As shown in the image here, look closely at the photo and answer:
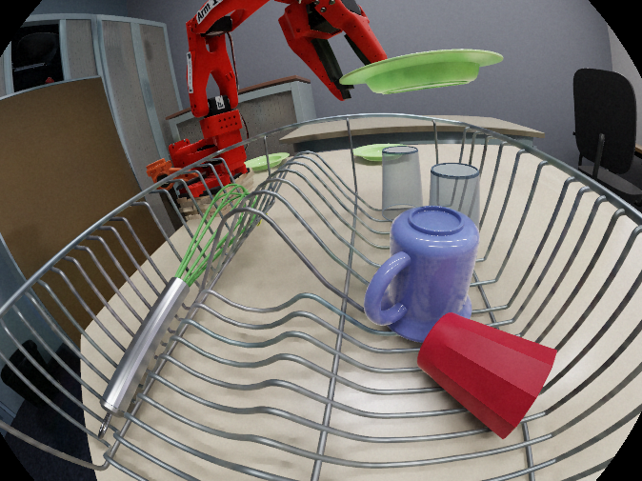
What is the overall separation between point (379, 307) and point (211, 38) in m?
0.370

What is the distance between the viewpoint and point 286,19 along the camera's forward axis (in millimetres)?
160

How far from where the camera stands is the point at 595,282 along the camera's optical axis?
11.9 centimetres

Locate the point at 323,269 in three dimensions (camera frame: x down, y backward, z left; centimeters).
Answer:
(2.3, -20.4, -0.2)

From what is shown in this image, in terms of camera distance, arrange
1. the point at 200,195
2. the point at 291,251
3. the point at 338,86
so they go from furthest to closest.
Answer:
the point at 200,195, the point at 291,251, the point at 338,86

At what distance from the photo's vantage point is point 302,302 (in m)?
0.174

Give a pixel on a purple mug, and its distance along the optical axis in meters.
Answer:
(440, 267), 0.103 meters

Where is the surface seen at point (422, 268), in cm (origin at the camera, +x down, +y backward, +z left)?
(1.2, -10.7, -4.6)

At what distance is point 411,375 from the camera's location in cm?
11.2

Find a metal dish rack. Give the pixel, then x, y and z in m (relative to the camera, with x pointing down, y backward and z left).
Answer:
[159, 365], at (0.069, -0.109, 0.090)

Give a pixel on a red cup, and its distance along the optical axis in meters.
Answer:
(511,365), 0.065 meters

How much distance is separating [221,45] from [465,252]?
36.0 cm

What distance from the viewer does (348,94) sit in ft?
0.634

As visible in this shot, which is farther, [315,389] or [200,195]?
[200,195]

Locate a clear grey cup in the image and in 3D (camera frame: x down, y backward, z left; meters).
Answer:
[393,203], at (-0.036, -0.235, -0.070)

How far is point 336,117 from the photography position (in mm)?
256

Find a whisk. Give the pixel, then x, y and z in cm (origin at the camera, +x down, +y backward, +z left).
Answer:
(174, 294), at (3.6, -14.8, 9.9)

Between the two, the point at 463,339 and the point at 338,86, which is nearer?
the point at 463,339

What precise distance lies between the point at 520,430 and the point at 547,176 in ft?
1.478

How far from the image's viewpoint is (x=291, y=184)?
0.177 metres

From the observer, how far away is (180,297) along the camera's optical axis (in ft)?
0.498

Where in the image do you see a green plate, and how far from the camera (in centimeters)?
(411, 72), 12.1 centimeters

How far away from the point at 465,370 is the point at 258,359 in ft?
0.366
